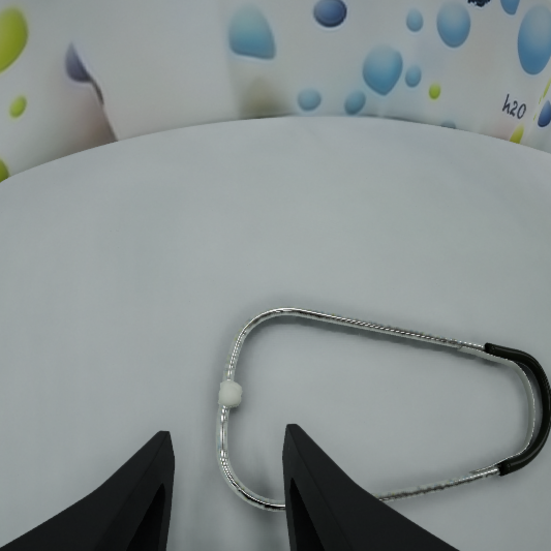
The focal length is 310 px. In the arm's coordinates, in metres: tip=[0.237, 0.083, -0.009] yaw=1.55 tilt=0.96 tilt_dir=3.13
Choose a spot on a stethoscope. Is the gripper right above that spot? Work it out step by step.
Stethoscope: at (234, 398)
Spot straight below the gripper: (231, 455)
Gap right in the image ~ 0.002 m
Gap up in the image ~ 0.021 m
Image right, in the arm's axes = (cos(yaw), sin(yaw)) = (cos(1.55), sin(1.55)) = (0.021, 1.000)
Image up, in the arm's axes = (-sin(yaw), cos(yaw)) = (-1.000, 0.021)
Move = gap right * image right + gap up * image up = 0.002 * (0.021, 1.000) + 0.021 * (-1.000, 0.021) = (-0.021, 0.002) m
Goal = tip + move = (0.237, 0.083) + (-0.021, 0.002) = (0.216, 0.085) m
Length of the move = sqrt((-0.021)**2 + 0.002**2) = 0.021 m
Lined up (within 0.02 m)? 0.021 >= 0.02, so no
